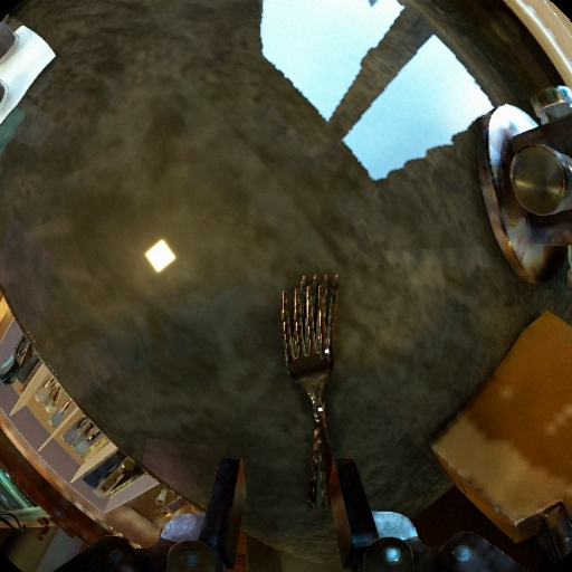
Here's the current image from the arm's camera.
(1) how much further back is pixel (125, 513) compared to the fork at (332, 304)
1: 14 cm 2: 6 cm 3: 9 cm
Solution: 1
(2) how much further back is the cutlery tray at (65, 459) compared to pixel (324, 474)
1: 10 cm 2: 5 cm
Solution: 1
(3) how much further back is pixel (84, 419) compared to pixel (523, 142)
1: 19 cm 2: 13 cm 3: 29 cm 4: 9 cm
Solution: 2
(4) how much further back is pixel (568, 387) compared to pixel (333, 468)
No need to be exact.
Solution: 3 cm
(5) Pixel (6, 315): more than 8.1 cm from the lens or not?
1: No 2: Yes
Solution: 2
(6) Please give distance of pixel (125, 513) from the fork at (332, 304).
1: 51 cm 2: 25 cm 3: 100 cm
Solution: 1
